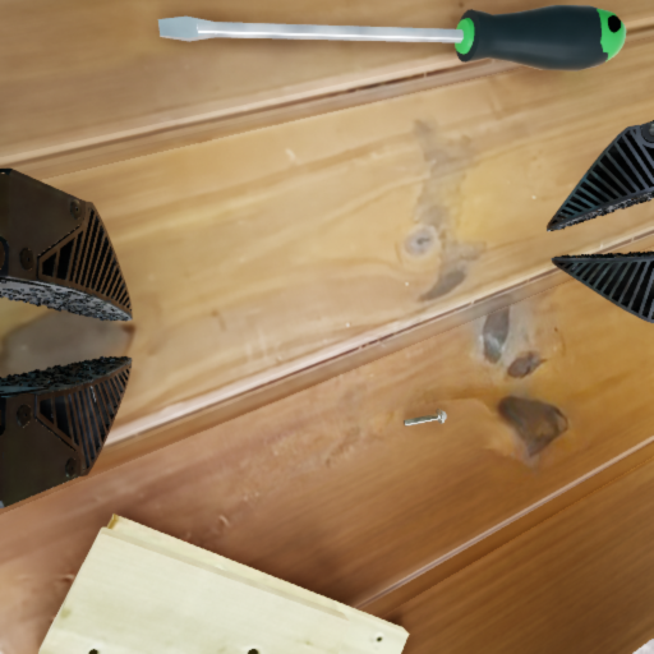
How much lateral travel brings the tool tip in line with the drilled wooden board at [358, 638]? Reply in plain English.
About 8.3 cm right.

need to line up on pixel [372, 646], how much each way
Reply in plain English.
9.0 cm right and 14.8 cm down should do it.

pixel [239, 653] relative to the jaws, all three axes please
Reply in plain English.
The move is 3.4 cm right, 13.4 cm down and 4.7 cm forward.

Before grasping pixel [623, 148], does the gripper need to go left?
no

Forward gap along the gripper's pointing direction between gripper tips and the drilled wooden board? Reply in plain English.
About 8.0 cm.

How far is pixel [372, 646] beyond where the jaws currently end, along the gripper axis? Reply in plain English.
Approximately 8.3 cm.

End effector frame, image vertical: up or down toward the drilled wooden board? Reply in plain English.
Down, in its own frame.

